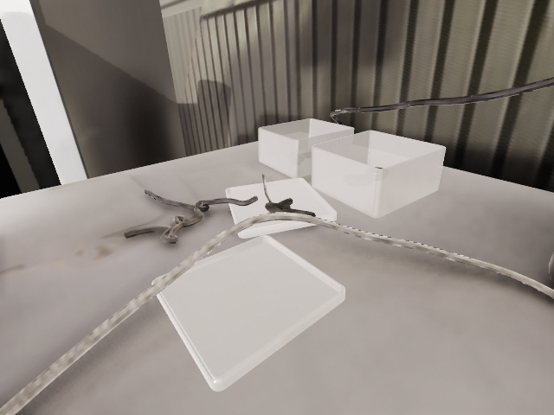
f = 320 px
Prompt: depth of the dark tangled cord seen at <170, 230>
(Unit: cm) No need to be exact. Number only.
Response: 16

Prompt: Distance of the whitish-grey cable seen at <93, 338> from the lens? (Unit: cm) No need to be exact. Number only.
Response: 9

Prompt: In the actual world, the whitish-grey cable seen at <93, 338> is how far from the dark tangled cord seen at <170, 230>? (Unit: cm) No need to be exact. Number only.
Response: 8

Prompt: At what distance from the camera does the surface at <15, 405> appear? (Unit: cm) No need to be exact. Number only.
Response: 7

